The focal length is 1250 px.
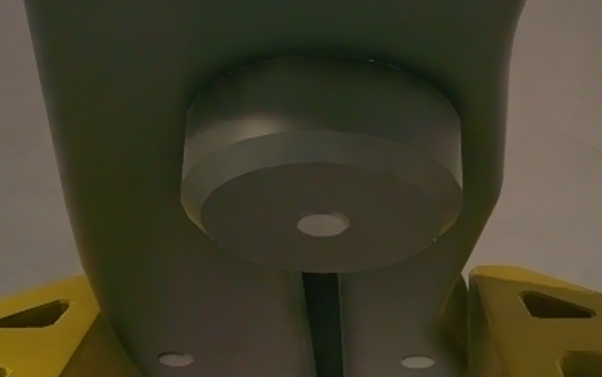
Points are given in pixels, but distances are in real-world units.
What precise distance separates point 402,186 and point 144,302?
36 millimetres

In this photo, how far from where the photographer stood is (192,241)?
0.283 feet

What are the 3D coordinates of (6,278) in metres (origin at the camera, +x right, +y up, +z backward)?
(-0.067, -0.021, -0.288)

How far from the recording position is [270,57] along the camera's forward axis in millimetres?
67

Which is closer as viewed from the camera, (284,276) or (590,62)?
(284,276)

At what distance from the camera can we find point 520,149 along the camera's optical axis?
0.733 ft

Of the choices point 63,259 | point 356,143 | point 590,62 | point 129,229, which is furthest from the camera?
point 63,259

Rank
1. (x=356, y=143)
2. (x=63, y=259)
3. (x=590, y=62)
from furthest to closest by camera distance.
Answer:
(x=63, y=259) → (x=590, y=62) → (x=356, y=143)

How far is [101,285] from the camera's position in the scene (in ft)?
0.307

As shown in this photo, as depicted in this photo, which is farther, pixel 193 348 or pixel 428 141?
pixel 193 348

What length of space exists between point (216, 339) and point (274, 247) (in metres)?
0.031

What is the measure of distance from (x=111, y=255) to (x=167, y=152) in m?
0.016

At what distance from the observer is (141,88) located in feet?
0.228

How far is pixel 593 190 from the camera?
228mm

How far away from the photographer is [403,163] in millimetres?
65

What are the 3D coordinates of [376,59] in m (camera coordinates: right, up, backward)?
(0.004, 0.007, -0.066)

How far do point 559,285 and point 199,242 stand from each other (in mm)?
35

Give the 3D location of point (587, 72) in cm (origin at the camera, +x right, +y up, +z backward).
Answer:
(4.8, 1.9, -20.6)

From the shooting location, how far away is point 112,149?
2.98 inches

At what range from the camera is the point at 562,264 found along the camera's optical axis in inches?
9.72

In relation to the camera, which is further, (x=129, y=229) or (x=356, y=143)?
(x=129, y=229)
